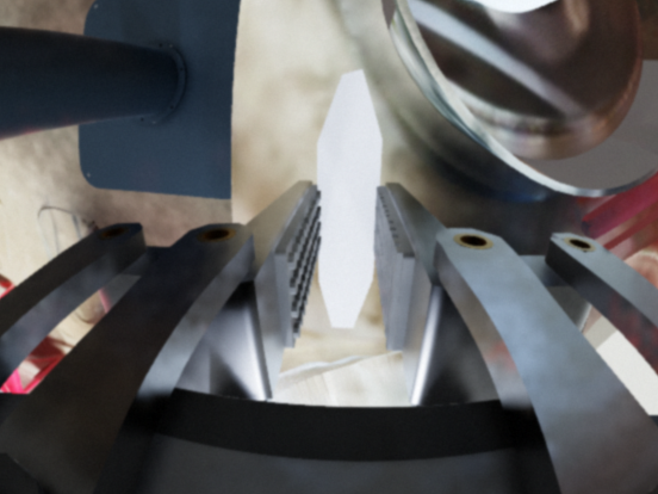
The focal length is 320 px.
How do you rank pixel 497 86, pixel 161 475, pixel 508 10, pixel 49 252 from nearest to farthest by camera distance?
pixel 161 475 < pixel 508 10 < pixel 497 86 < pixel 49 252

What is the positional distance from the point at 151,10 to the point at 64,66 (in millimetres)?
395

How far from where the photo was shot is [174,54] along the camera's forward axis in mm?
563

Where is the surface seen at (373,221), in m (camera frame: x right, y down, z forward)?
(0.015, -0.008, 0.105)

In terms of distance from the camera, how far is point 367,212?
0.104m

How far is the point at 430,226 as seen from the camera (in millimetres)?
62

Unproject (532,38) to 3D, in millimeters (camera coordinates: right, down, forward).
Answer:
(73, -76, 85)

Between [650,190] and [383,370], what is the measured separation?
15.8cm

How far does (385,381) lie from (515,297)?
0.437ft

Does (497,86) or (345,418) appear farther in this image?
(497,86)

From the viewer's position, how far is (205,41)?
56.1 cm

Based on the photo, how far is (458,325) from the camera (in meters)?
0.042

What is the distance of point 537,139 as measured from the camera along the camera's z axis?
10.1 centimetres

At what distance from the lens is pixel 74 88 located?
317mm

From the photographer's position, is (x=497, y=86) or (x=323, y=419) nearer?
(x=323, y=419)

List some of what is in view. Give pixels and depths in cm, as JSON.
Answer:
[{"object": "white strip", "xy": [343, 155], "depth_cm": 9.7}]

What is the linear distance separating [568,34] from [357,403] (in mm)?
187

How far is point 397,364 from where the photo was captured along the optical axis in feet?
0.484
